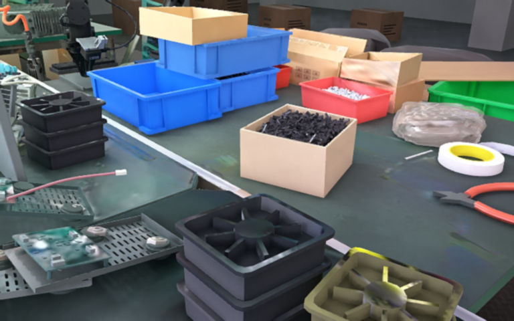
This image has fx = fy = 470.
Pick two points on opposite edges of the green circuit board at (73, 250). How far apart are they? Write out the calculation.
Actual span ~ 18.4 cm
Endpoints: (15, 267), (162, 226)
Span in the image = sqrt((162 - 15)**2 + (267 - 226)**2) = 153 px
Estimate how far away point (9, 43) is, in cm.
208.6
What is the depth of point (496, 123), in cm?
109.9
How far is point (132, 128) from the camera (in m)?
1.04
